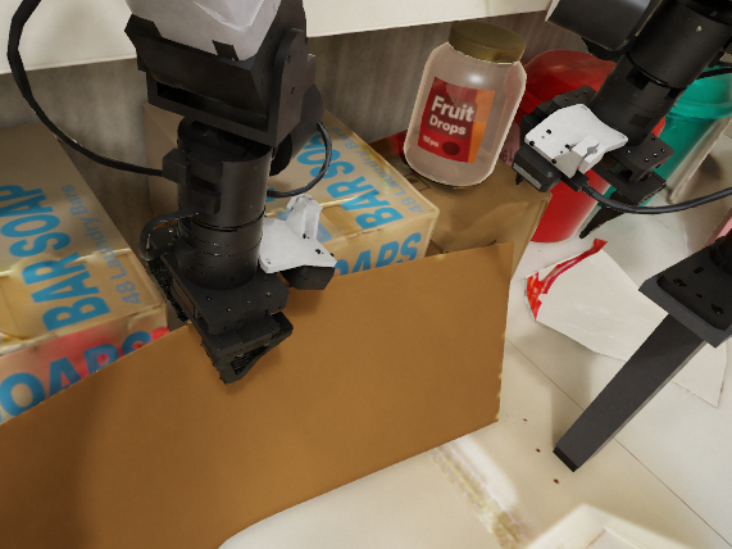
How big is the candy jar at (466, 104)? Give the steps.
Physical size ≈ 17.0 cm
Opposite edges: (445, 184), (479, 60)
Apparent size = √((479 - 445)² + (184 - 60)²) = 129 px
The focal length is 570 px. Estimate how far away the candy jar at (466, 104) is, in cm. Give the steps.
Depth = focal length · physical size / apparent size = 570 · 17.0 / 129 = 75.1 cm
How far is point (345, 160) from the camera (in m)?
0.672
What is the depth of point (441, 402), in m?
0.740
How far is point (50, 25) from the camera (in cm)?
34.1
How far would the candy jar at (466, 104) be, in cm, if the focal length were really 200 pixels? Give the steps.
Depth = focal length · physical size / apparent size = 200 · 17.0 / 129 = 26.4 cm
